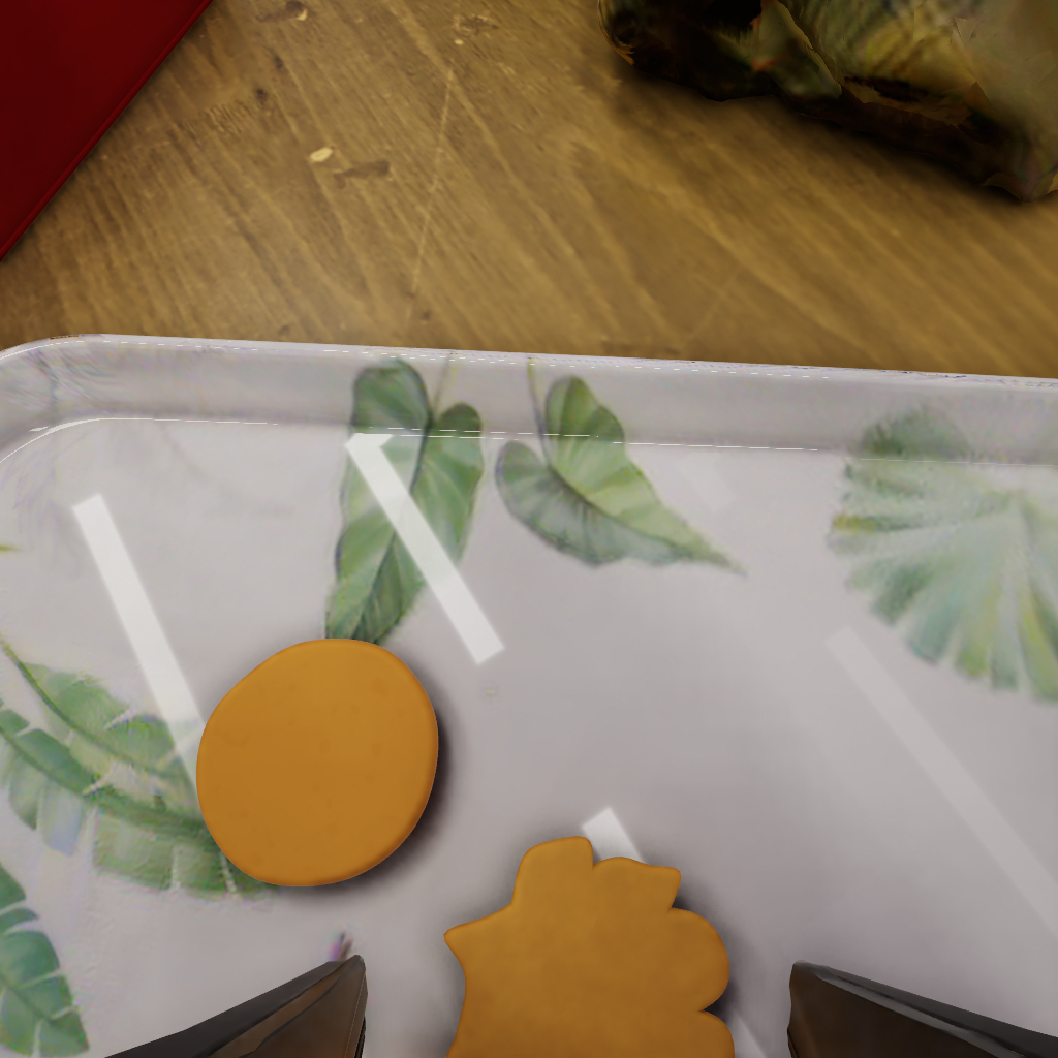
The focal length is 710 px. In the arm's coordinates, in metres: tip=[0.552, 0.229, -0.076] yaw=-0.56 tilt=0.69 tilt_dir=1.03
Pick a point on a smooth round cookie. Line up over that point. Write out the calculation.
Smooth round cookie: pixel (309, 755)
Going straight down, the gripper lands at: (574, 917)
Gap right in the picture ≈ -0.046 m
Gap up in the picture ≈ 0.025 m
Picture right, in the arm's axes = (cos(yaw), sin(yaw)) = (cos(-0.56), sin(-0.56)) = (0.847, -0.531)
Picture up, in the arm's axes = (-sin(yaw), cos(yaw)) = (0.531, 0.847)
Move = gap right · picture right + gap up · picture up = -0.046 · (0.847, -0.531) + 0.025 · (0.531, 0.847) = (-0.026, 0.046) m
Target = tip + move = (0.552, 0.229) + (-0.026, 0.046) = (0.526, 0.275) m
Length of the move = √((-0.026)² + 0.046²) = 0.053 m
Lined up to begin with (within 0.02 m)? 0.053 ≥ 0.02, so no
